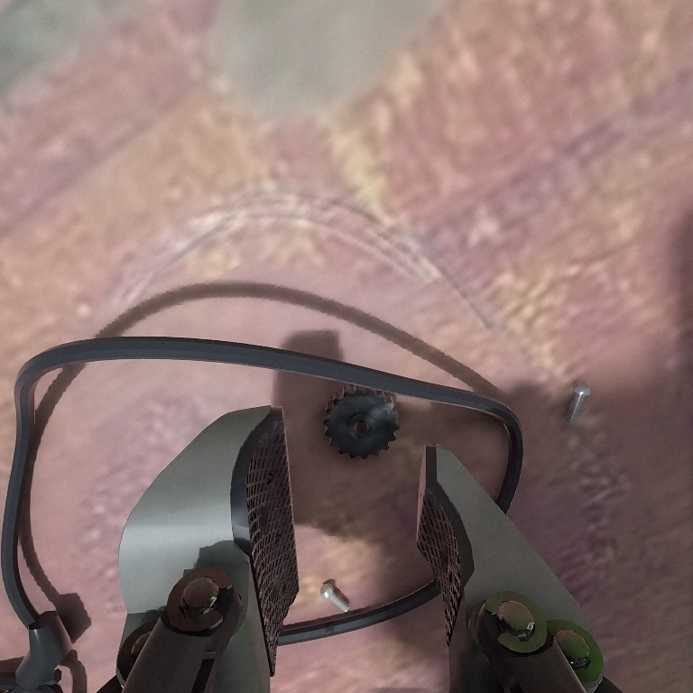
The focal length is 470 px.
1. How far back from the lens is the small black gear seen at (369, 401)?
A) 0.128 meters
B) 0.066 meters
A
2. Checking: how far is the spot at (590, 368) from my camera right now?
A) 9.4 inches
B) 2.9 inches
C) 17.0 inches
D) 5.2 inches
D
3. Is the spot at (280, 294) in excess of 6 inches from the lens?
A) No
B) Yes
A
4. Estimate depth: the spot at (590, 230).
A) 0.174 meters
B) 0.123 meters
B
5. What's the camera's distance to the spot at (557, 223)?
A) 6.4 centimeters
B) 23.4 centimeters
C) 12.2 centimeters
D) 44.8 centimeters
C
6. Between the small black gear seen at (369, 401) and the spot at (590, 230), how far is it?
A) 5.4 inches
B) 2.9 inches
B
